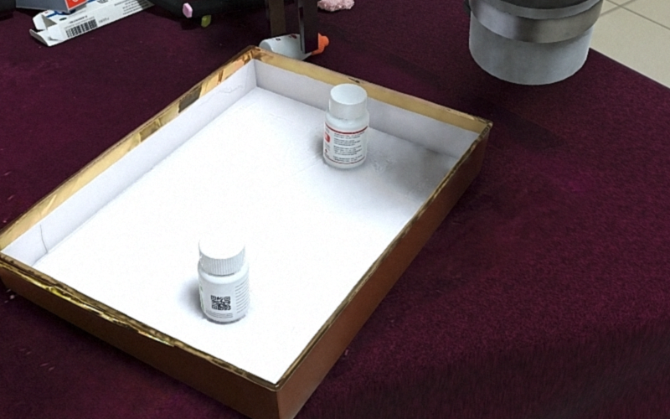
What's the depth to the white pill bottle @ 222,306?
551 mm.
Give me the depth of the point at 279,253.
617 mm.
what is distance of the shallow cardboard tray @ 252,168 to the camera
690 mm.
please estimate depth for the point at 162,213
645 mm.
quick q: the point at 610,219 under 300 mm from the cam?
No.
